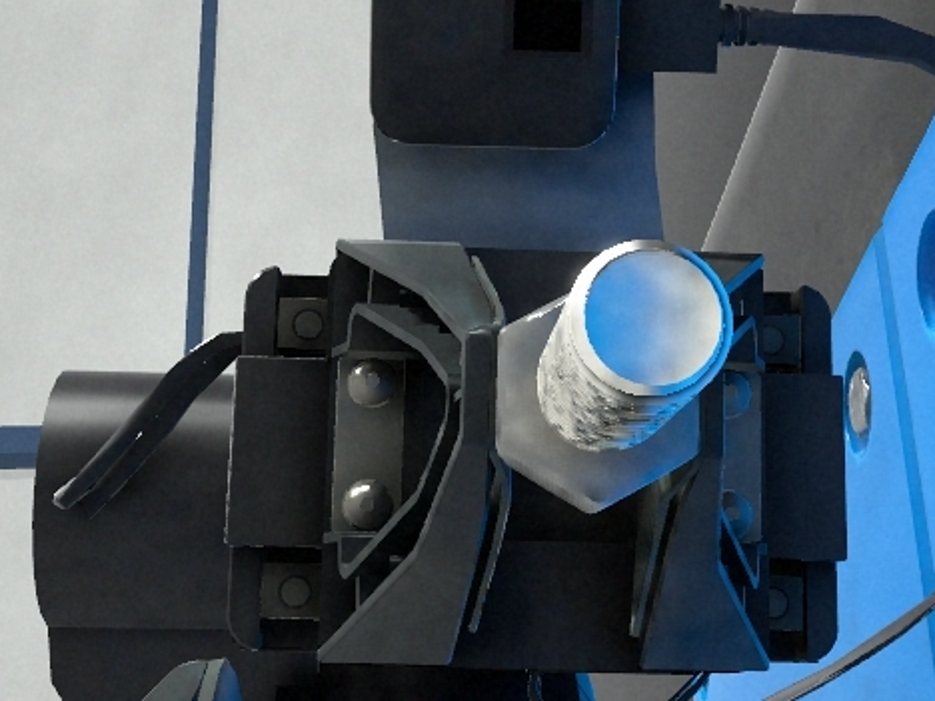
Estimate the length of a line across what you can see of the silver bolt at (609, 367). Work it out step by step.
Real span ≈ 2.4 cm
Edge pixels: (557, 299), (683, 463)
Span in the image = √((683 − 557)² + (463 − 299)²) = 207 px
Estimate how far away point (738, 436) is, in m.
0.262
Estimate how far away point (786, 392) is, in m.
0.276
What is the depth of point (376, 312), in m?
0.244
